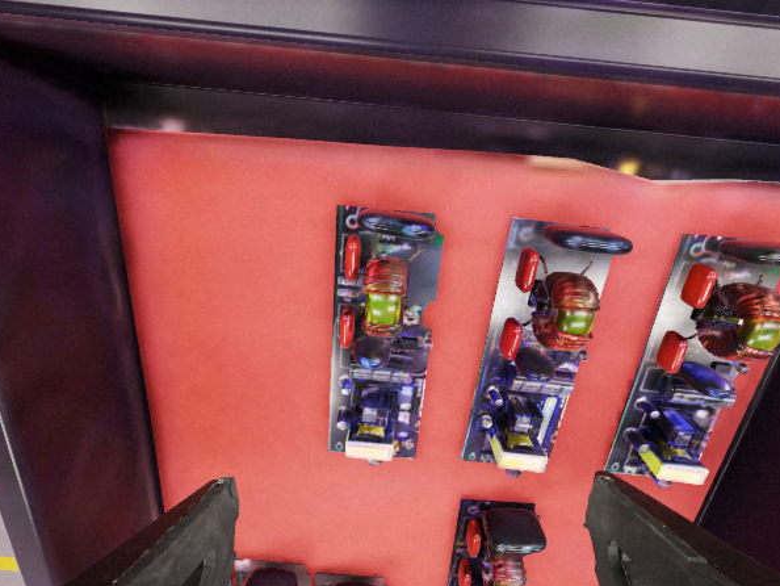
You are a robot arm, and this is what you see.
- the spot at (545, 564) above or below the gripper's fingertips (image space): below
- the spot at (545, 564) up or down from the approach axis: down
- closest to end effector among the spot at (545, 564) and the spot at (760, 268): the spot at (760, 268)
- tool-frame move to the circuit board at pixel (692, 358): right 7 inches; down 2 inches; forward 6 inches
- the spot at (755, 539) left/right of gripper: right
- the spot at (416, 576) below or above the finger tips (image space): below
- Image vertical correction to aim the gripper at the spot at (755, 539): down
